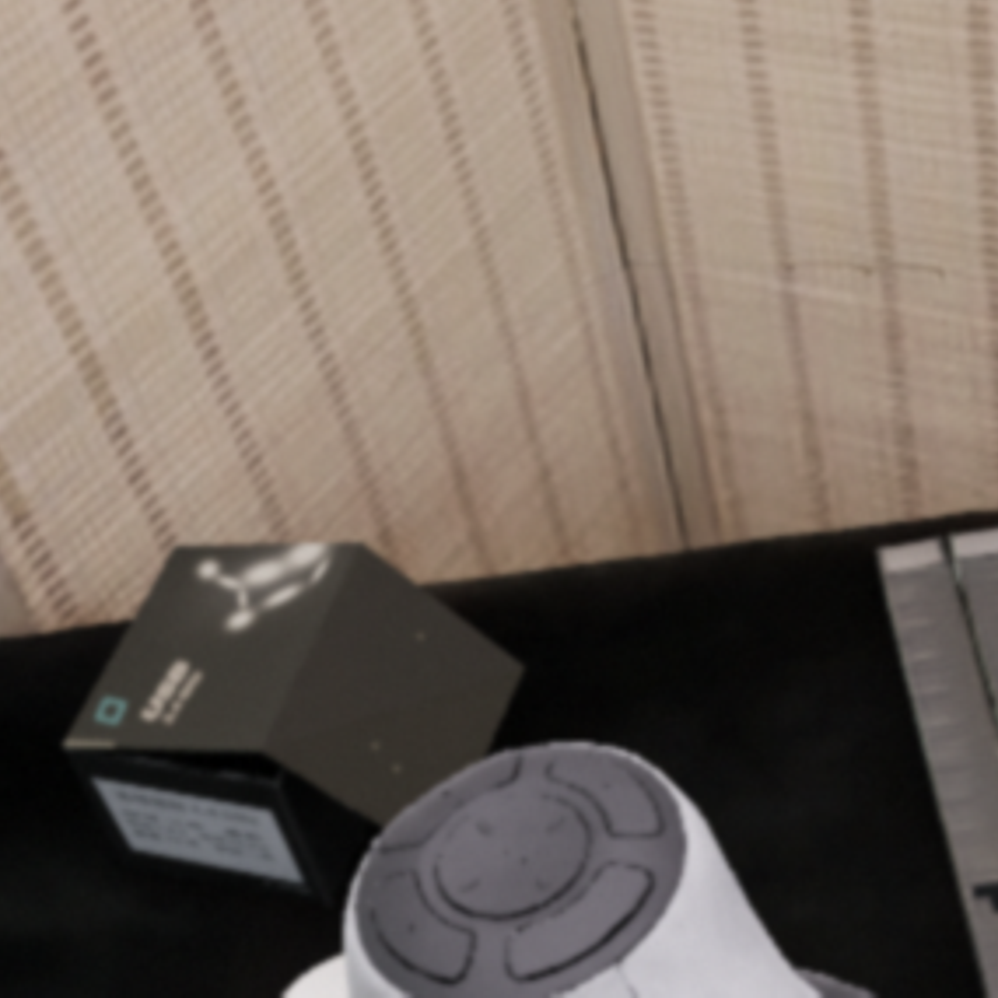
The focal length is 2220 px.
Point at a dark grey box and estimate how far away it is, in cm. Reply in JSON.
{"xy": [208, 740], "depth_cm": 84.1}
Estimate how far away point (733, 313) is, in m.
1.409
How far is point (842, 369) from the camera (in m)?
1.389
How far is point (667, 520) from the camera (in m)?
1.560
